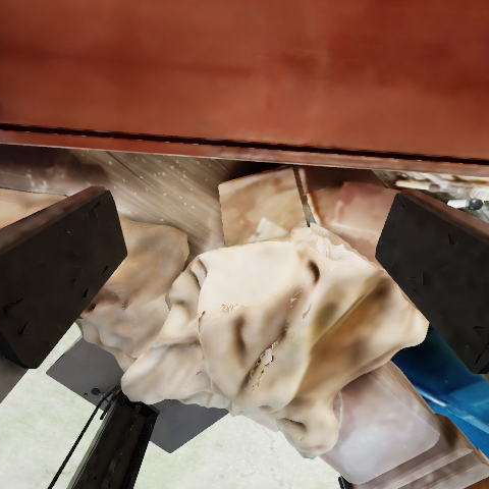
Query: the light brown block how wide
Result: ~6.1 centimetres.
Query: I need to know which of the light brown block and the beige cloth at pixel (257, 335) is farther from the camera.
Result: The light brown block.
